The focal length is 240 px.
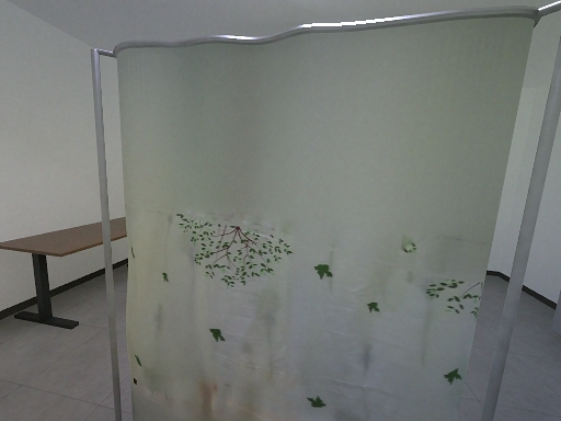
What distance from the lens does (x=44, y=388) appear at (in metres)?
1.57

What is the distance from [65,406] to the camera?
1466mm

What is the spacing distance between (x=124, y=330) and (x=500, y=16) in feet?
9.47

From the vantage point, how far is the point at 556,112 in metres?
0.43

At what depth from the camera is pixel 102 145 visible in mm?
728

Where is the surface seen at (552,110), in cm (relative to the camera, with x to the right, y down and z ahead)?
(49.5, -18.2, 43.7)

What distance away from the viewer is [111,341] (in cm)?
82.5

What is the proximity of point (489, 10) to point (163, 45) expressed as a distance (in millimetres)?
724

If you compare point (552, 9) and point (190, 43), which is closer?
point (552, 9)

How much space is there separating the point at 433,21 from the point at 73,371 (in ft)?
8.69

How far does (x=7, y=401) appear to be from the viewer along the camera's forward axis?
1476 mm

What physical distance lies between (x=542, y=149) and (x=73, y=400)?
244.6 centimetres

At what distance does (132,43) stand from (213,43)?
0.23m

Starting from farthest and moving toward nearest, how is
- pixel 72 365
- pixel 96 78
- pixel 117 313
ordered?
pixel 117 313, pixel 72 365, pixel 96 78

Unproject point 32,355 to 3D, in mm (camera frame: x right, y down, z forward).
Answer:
(-1892, 1107, 1833)

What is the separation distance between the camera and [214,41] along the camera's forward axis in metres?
0.60

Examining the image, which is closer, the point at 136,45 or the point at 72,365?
the point at 136,45

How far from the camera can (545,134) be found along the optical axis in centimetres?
44.6

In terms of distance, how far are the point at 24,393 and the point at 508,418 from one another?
10.147 feet

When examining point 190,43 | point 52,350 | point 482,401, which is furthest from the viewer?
point 52,350

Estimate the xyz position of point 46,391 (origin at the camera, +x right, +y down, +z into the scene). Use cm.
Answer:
(-151.0, 117.0, 155.1)

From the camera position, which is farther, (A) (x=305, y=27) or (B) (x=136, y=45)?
(B) (x=136, y=45)

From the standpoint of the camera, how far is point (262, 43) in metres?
0.59
